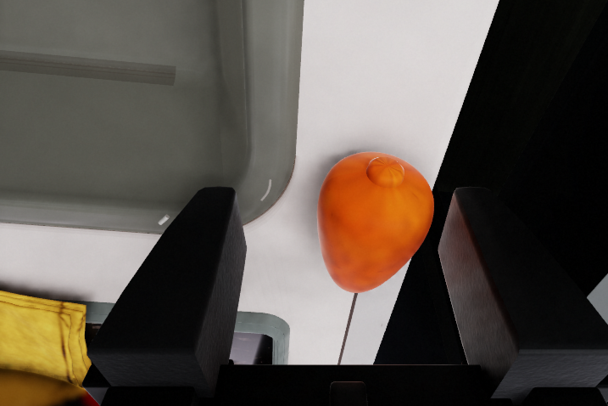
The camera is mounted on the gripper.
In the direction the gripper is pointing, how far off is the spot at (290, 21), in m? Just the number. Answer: 0.016
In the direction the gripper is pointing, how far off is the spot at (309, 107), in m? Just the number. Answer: 0.020
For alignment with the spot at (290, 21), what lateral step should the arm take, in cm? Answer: left by 1.3
